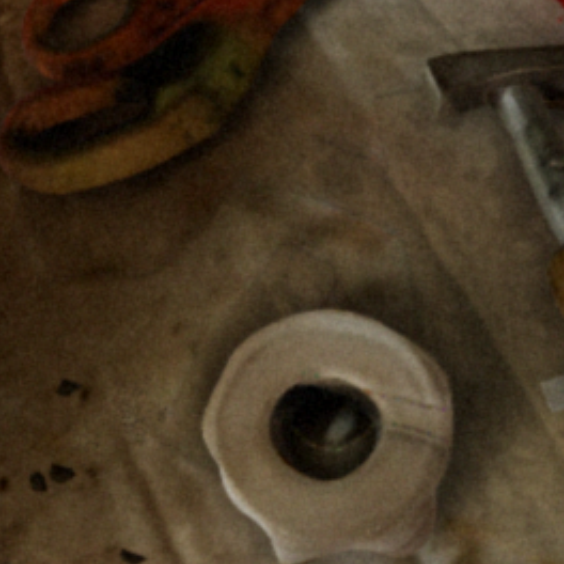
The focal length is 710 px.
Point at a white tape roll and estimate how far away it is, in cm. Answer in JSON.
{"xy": [351, 451], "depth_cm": 17.7}
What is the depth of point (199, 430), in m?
0.18
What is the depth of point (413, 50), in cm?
23.1
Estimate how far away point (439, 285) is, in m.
0.20
